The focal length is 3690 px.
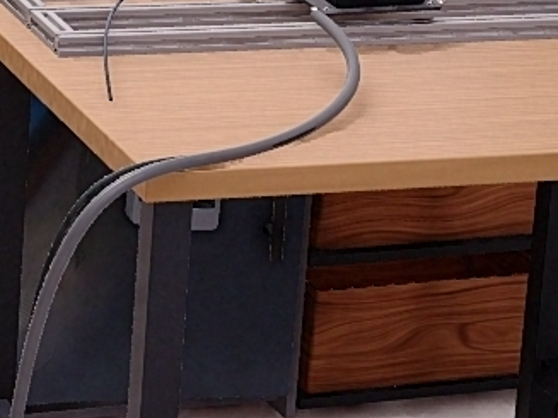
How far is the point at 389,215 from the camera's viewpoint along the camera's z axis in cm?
399.5

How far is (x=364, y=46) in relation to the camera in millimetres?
3522

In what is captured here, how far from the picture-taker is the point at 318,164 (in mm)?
3165

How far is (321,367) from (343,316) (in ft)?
0.202

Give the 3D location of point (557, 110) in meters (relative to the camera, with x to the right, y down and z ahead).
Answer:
(0.254, -0.090, 3.370)

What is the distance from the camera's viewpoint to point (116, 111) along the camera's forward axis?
3.267m

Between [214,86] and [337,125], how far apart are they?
5.74 inches

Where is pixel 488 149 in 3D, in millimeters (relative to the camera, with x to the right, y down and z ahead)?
(184, -52, 3241)

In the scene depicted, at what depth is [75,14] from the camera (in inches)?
137.61

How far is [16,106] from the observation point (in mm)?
3559

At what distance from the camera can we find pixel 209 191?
10.285 feet

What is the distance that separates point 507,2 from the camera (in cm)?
366.0

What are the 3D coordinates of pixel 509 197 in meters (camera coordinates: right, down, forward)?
(0.252, -0.013, 4.048)

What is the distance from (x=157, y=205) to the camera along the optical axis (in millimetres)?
3141
